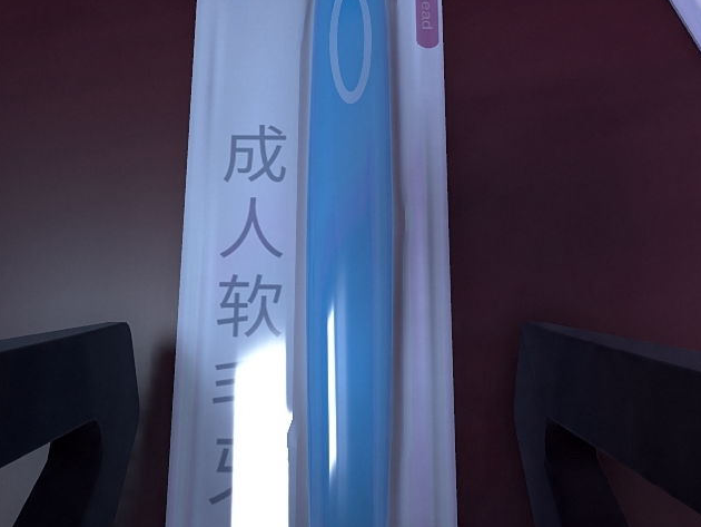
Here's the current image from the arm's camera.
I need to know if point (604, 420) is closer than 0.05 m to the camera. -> no
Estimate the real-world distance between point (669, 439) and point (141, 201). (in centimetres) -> 8.5 cm
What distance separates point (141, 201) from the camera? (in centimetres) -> 11.5 cm
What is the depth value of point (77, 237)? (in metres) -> 0.113 m
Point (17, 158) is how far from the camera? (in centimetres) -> 11.6 cm
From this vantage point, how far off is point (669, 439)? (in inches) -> 2.1 in
